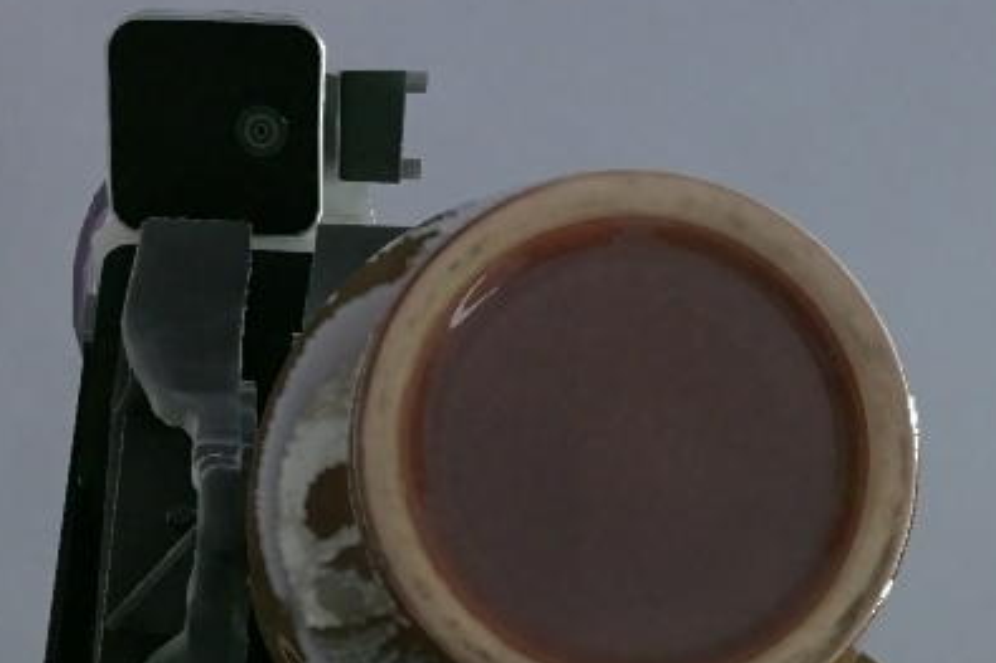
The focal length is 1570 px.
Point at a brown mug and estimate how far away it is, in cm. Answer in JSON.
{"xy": [608, 593], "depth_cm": 11.5}
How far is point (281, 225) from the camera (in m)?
0.310
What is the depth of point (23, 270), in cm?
69.0
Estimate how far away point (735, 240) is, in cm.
11.7
